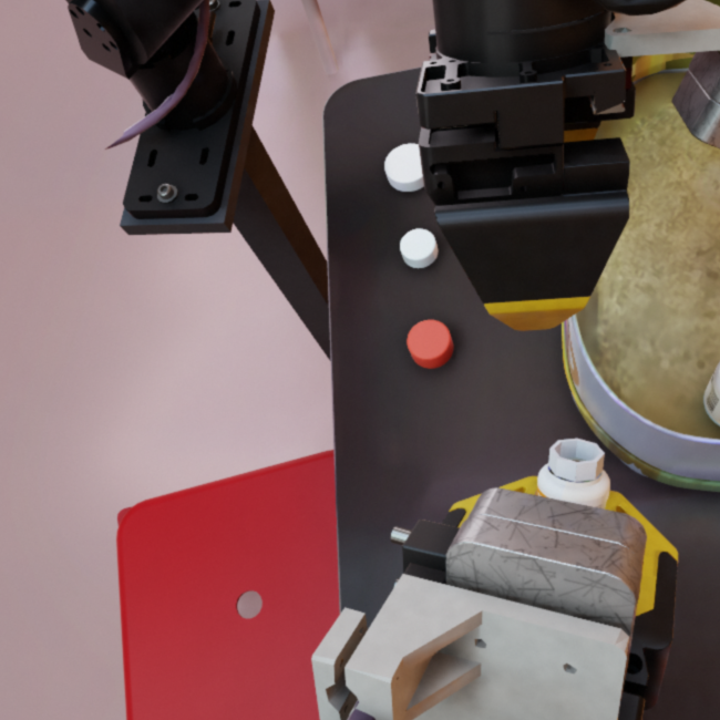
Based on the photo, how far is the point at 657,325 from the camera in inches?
16.99

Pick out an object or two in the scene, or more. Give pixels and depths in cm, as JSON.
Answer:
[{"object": "white bottle", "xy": [715, 394], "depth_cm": 37.8}]

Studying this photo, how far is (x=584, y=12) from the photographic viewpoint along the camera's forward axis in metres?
0.221

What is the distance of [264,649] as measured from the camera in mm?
733

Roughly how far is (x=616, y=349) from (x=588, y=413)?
5.4cm

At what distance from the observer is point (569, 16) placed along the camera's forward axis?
0.219 m

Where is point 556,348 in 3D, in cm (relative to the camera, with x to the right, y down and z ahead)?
(12.1, -0.7, 44.7)

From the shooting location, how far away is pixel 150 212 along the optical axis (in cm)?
54.6

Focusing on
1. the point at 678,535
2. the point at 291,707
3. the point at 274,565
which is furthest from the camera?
the point at 274,565

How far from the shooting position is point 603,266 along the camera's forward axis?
0.236 metres

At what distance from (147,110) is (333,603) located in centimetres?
47.2

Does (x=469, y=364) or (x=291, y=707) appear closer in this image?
(x=469, y=364)

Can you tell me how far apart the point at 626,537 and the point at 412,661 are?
53 mm

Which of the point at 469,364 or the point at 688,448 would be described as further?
the point at 469,364

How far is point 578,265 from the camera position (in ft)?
0.778

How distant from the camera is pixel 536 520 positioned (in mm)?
163

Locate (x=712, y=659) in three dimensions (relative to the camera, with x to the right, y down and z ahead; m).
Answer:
(0.180, 0.153, 0.356)

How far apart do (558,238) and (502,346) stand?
0.228 metres
